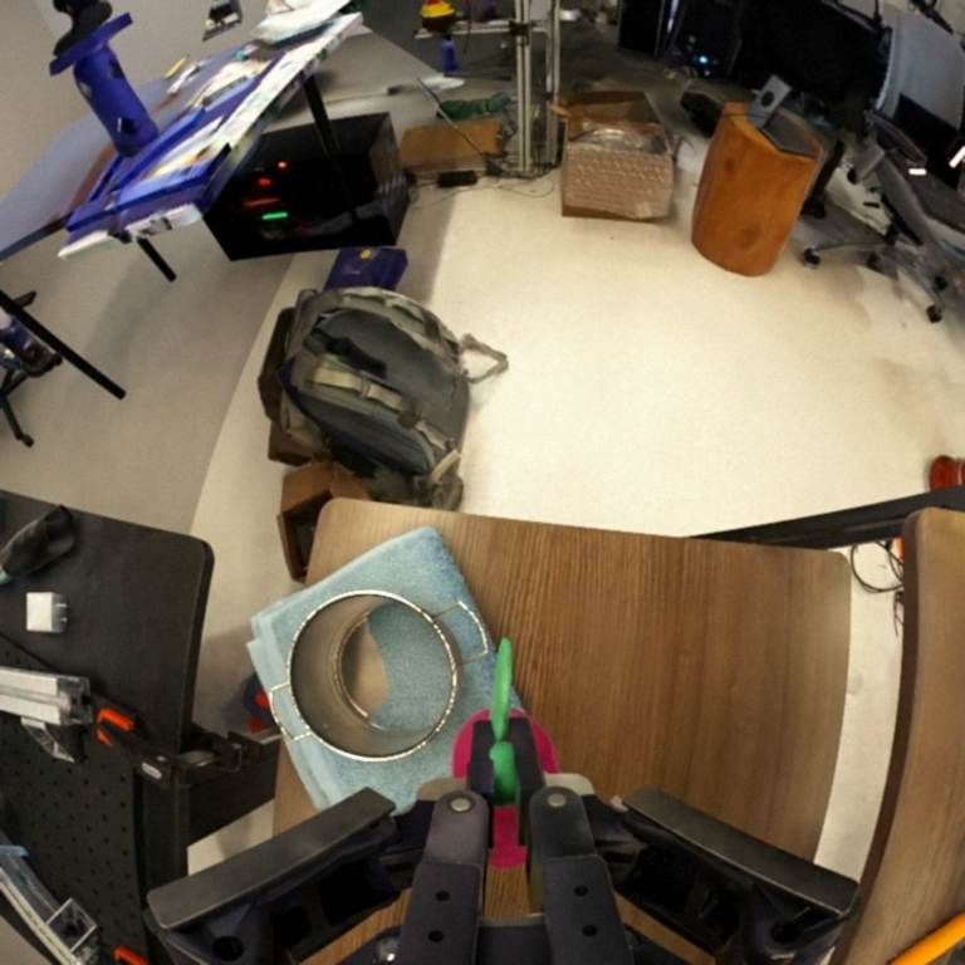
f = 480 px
Teleop check — nudging the hand 400mm forward, would it still be short of the white charger seen at 40,615? Answer yes or no.
No
Teleop check — nudging the hand 70mm forward, would it still be short of the steel pot seen at 341,652? Answer yes or no.
Yes
Can you confirm the steel pot seen at 341,652 lies to the right of the end effector? Answer yes or no.
No
